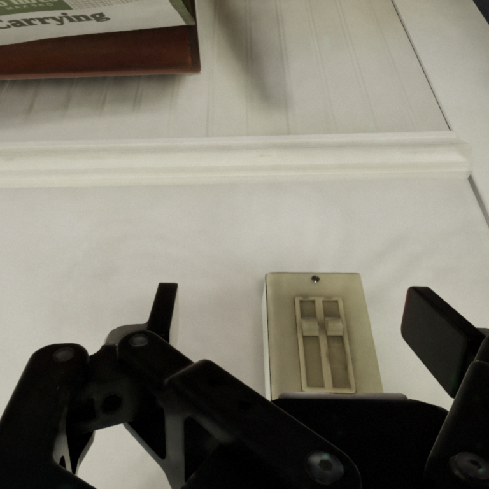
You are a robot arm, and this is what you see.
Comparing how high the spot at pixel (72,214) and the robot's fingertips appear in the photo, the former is higher.
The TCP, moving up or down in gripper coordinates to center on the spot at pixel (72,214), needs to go 3.8 cm down.
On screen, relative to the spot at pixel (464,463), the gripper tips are higher.
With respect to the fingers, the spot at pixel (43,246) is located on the left.
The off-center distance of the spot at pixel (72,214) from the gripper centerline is 16.8 cm to the left.
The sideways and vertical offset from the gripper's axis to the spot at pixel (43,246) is 18.9 cm to the left and 6.1 cm down.
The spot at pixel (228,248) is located 21.2 cm from the end effector's fingertips.
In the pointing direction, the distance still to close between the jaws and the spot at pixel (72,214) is 24.9 cm.
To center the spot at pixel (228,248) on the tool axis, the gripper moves 1.3 cm to the left and 5.8 cm down.
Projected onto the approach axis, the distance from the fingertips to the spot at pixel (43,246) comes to 21.9 cm.
